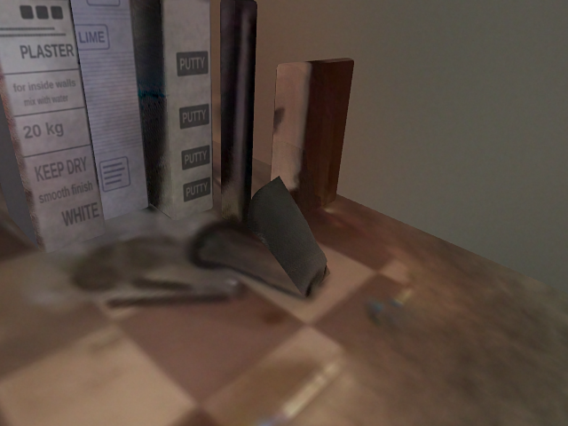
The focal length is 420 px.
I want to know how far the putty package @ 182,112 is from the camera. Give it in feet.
4.0 ft
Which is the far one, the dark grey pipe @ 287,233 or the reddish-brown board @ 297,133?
the reddish-brown board
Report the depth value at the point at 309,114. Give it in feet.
4.1 ft
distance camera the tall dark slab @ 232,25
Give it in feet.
3.6 ft
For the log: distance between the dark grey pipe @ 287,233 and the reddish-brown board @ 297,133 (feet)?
1.3 ft
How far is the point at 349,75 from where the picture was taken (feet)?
4.4 ft
